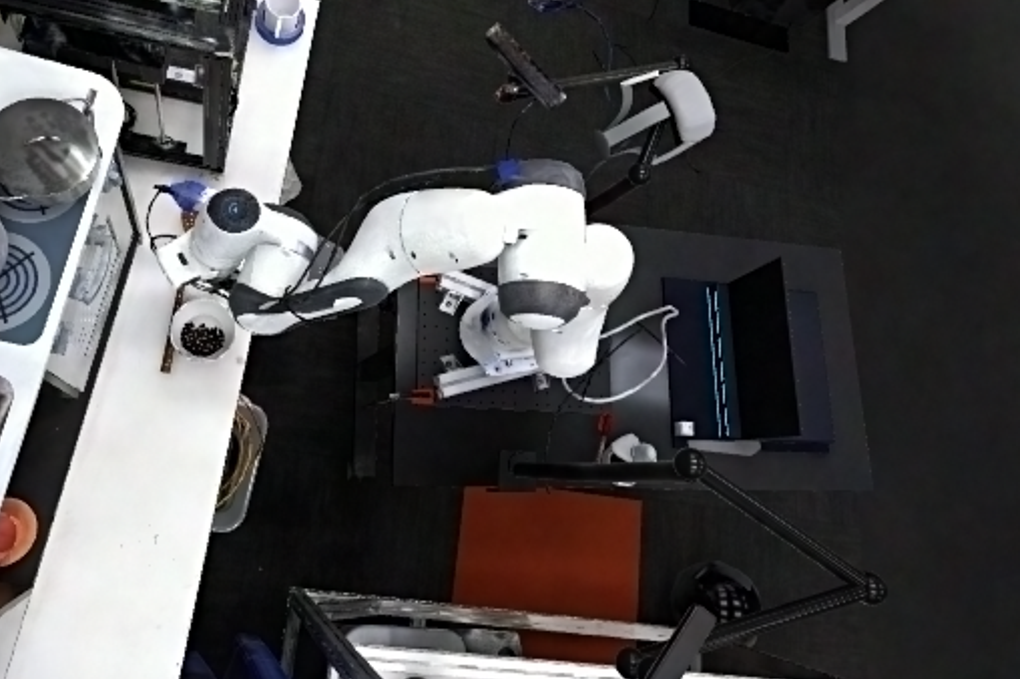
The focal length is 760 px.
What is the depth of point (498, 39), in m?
1.27
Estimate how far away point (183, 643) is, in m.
1.28
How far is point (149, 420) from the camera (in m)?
1.36
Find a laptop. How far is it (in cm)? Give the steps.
Pixel: (786, 362)
Edges: (761, 265), (777, 441)
Apparent size = √((777 - 761)² + (441 - 265)²) = 177 px
Actual size ≈ 36.8 cm
Depth = focal length · actual size / apparent size = 760 · 36.8 / 177 = 158.0 cm
